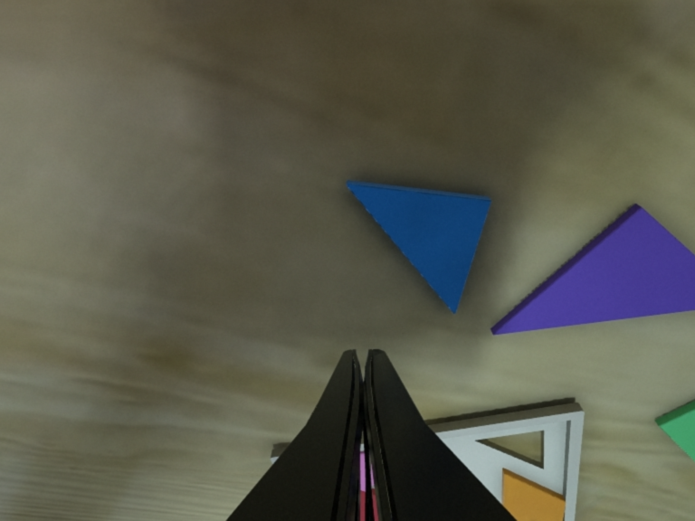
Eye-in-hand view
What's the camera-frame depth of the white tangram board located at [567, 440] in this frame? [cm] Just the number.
15.5
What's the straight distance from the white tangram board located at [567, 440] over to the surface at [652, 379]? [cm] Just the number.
4.0
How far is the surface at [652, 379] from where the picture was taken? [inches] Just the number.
5.6
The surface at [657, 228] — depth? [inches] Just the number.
4.2
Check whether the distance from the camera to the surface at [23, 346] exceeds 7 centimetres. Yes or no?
yes
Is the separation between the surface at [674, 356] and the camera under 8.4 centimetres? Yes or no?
no
